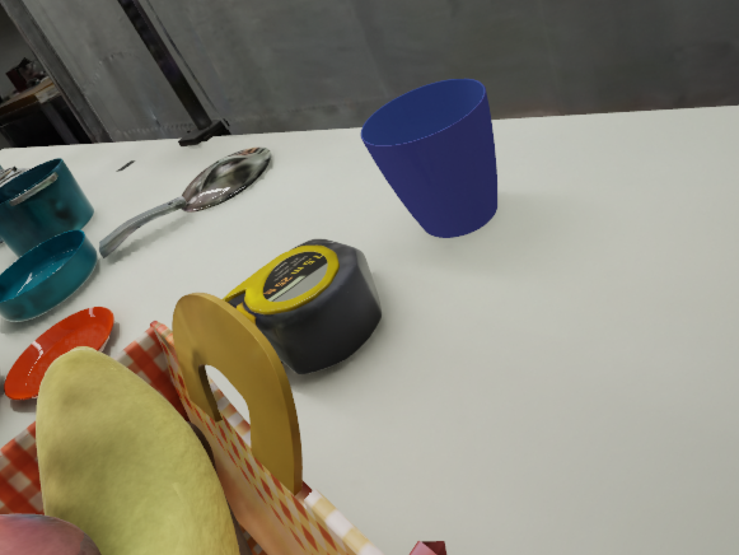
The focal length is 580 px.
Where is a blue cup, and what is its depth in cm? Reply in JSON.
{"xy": [415, 134], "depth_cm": 39.1}
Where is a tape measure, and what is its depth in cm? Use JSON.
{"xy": [307, 322], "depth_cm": 30.0}
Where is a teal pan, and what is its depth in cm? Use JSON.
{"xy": [43, 285], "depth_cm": 53.7}
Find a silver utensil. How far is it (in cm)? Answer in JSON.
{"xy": [202, 187], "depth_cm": 61.5}
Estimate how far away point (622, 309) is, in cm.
26.6
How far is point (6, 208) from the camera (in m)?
0.667
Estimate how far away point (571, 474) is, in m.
0.216
